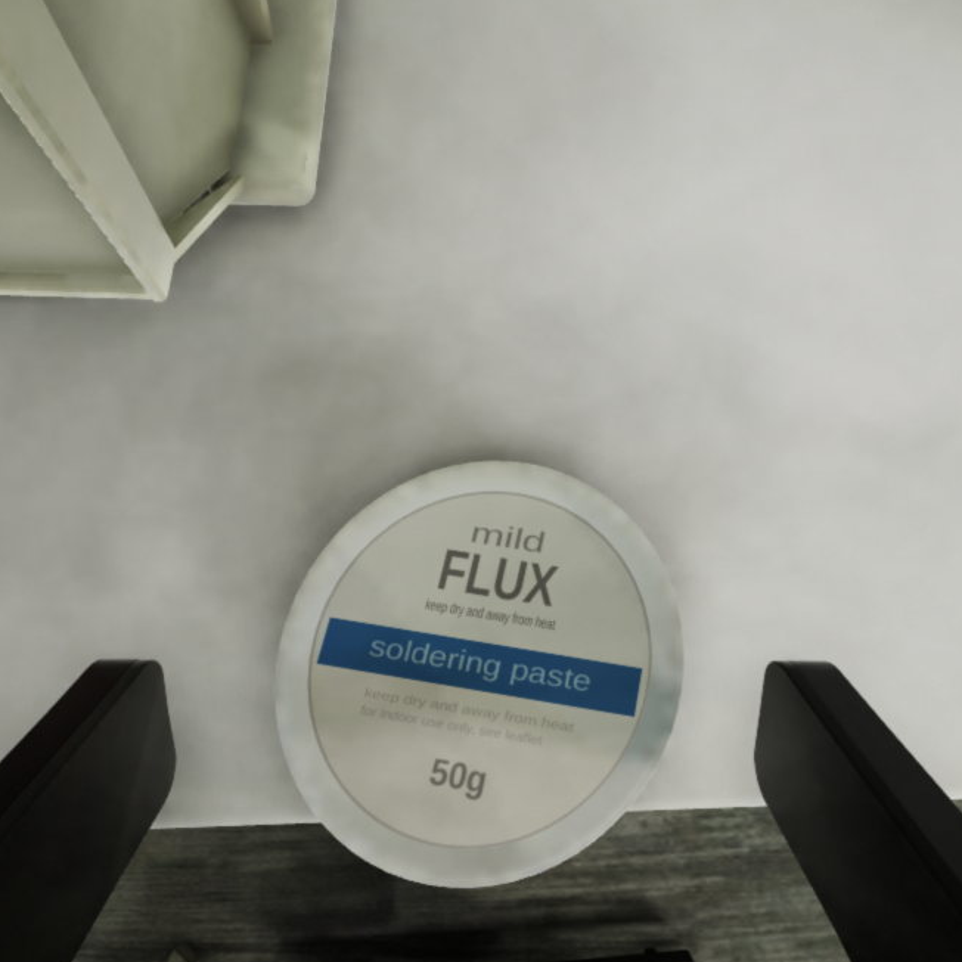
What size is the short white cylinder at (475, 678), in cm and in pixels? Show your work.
True size ≈ 5.9 cm
Opposite edges: (326, 828), (632, 521)
Size in pixels = √((632 - 326)² + (828 - 521)²) = 433 px
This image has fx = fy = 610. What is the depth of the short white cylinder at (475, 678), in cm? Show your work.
Depth = focal length · true size / size in pixels = 610 · 5.9 / 433 = 8.3 cm
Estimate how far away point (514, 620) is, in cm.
8.8
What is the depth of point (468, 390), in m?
0.128
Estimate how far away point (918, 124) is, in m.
0.144
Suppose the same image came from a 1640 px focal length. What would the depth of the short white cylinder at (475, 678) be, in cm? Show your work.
Depth = focal length · true size / size in pixels = 1640 · 5.9 / 433 = 22.3 cm
